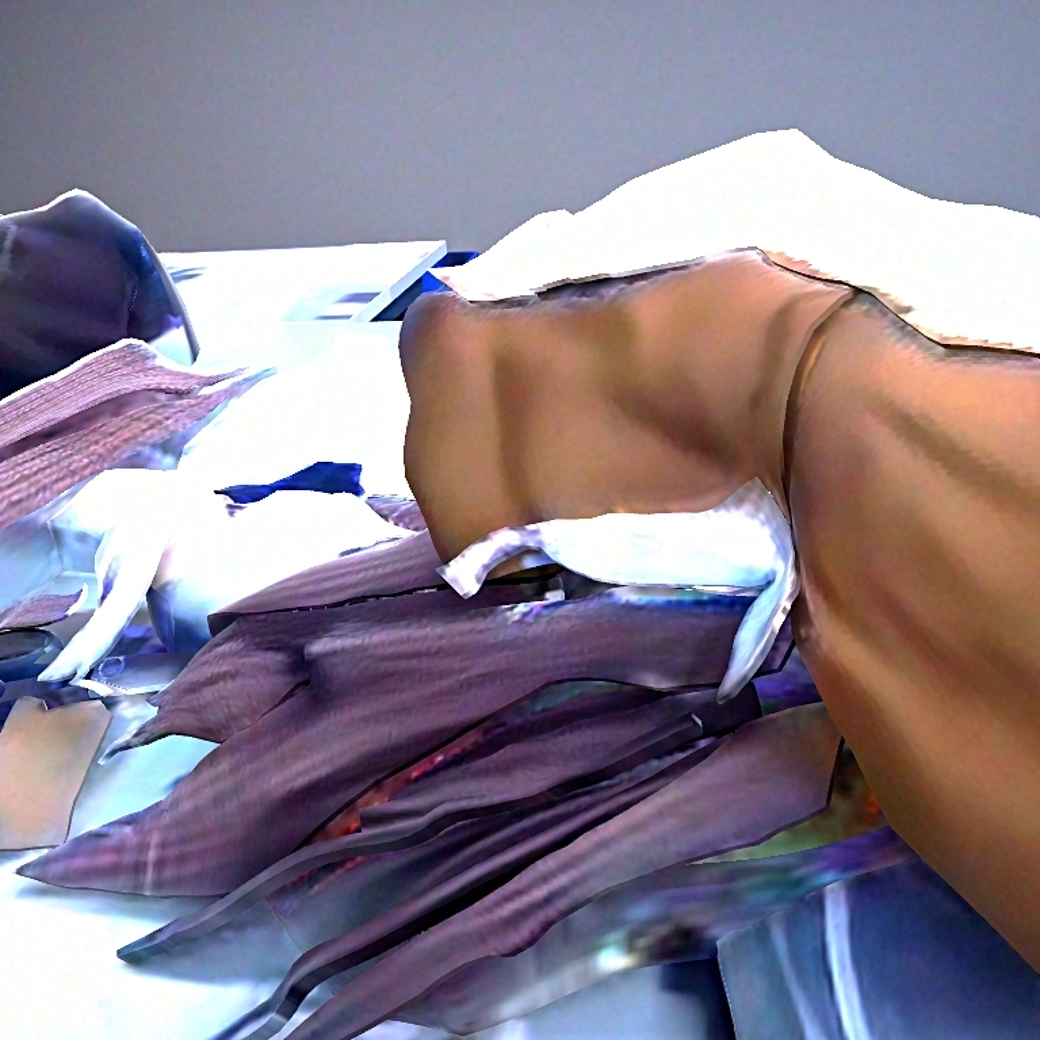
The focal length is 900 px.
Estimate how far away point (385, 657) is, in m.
0.34
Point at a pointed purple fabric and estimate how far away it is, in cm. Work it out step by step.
Position in the image: (348, 723)
Edges: (16, 874), (685, 590)
Size in the image = sqrt((685 - 16)**2 + (874 - 590)**2) = 727 px
True size ~ 29.3 cm
Distance from the camera = focal length * true size / size in the image = 900 * 29.3 / 727 = 36.3 cm
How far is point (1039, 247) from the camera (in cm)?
31.7
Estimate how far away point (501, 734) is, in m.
0.33
